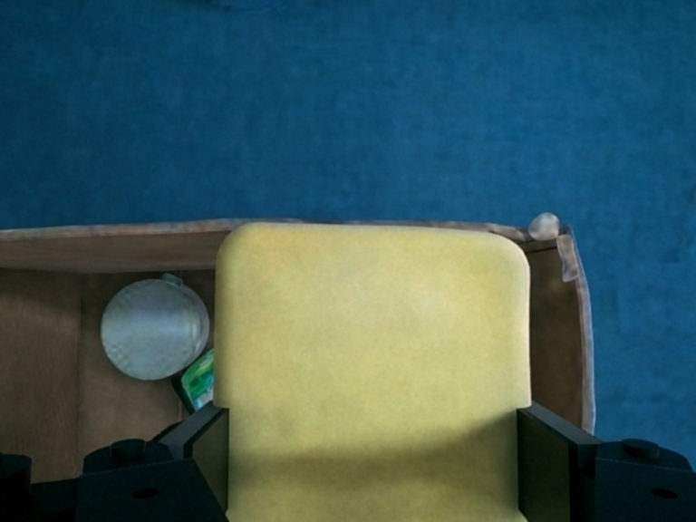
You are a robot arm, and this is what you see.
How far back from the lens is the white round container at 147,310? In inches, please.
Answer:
10.5 inches
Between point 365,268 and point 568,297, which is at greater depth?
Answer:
point 568,297
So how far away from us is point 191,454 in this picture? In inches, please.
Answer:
3.2 inches
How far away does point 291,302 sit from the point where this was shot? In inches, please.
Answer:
4.2 inches
